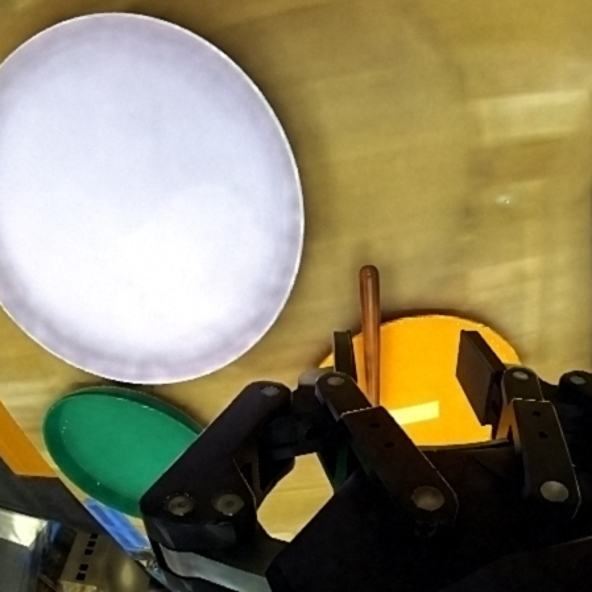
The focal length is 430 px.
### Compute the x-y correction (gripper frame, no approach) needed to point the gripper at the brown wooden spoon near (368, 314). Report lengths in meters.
left by 0.005 meters, then down by 0.018 meters

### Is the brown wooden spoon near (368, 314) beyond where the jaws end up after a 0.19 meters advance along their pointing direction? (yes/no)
no

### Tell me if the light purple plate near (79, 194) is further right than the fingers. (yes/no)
no

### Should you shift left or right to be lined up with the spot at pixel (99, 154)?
left

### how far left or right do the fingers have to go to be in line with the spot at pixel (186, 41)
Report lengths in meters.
left by 0.106 meters

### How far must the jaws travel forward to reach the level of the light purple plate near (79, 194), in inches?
3.6 inches

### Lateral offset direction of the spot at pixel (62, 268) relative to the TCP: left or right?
left

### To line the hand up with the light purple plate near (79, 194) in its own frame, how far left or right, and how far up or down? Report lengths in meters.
left by 0.189 meters, then up by 0.061 meters

